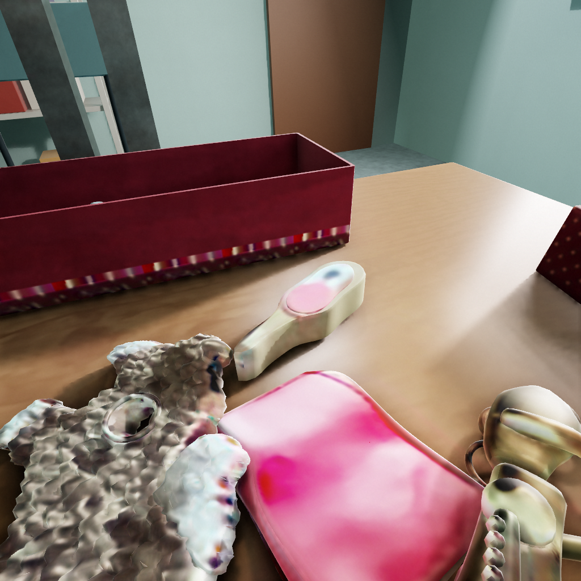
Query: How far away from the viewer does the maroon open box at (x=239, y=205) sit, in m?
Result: about 0.132 meters
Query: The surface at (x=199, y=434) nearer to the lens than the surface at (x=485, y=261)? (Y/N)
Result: Y
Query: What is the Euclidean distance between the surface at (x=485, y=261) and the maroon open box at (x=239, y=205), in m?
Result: about 0.101 meters
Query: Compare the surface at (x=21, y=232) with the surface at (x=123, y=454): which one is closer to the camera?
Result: the surface at (x=123, y=454)
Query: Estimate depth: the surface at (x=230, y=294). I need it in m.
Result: about 0.131 meters
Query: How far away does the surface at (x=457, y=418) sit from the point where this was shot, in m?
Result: about 0.087 meters
